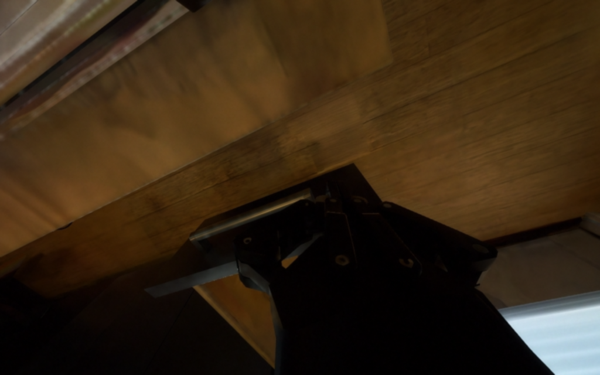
Prompt: What's the camera depth reading for the point at 584,185 (inches)?
Response: The z-distance from the camera to the point at 584,185 is 35.6 in.

Prompt: depth from camera for the point at 59,174
(in inches)
Response: The depth of the point at 59,174 is 5.4 in.

Prompt: Would you say the point at 436,217 sits under 70 in away from the camera?
Response: Yes

Prompt: Which one is less deep in the scene, the point at 583,169 or the point at 463,81?
Response: Of the point at 583,169 and the point at 463,81, the one in front from the camera's view is the point at 463,81.

Prompt: is the point at 169,344 nearer to camera compared to the point at 47,171
Response: No

Prompt: Estimate, in the real 3D scene, the distance from the point at 583,169 to the point at 584,185. (in inches)
Response: The Euclidean distance from the point at 583,169 to the point at 584,185 measures 4.0 in.

